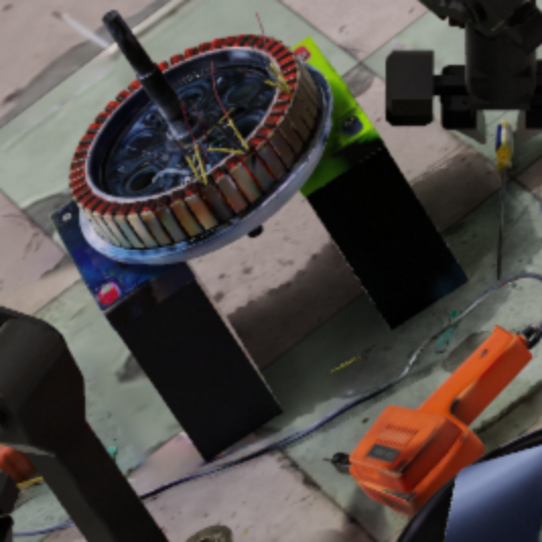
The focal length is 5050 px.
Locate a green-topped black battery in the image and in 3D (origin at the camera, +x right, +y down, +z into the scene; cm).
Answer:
[404, 258], at (10.7, -1.0, 403.9)

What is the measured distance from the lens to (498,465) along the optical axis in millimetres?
3620

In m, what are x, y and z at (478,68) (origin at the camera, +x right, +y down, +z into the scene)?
(0.165, -0.162, 4.023)

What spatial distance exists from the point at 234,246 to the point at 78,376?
72.3cm

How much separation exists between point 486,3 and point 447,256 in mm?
243

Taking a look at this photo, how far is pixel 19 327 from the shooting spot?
355.2cm

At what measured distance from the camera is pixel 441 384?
3978mm

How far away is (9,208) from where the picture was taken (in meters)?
4.513

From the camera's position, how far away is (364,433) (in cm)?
398.0

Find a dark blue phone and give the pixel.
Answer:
(500,522)

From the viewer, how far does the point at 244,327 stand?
13.705ft

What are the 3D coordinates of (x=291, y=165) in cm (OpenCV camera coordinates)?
(1.6, -8.2, 394.3)

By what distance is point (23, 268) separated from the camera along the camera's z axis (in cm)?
442.1

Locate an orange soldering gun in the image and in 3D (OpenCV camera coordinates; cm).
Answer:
(388, 453), at (8.9, 13.8, 382.3)

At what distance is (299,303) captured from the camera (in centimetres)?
416.5

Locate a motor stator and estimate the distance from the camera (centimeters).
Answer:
(195, 116), 400.6 centimeters

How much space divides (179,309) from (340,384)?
154 mm

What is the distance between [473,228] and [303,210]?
8.00 inches
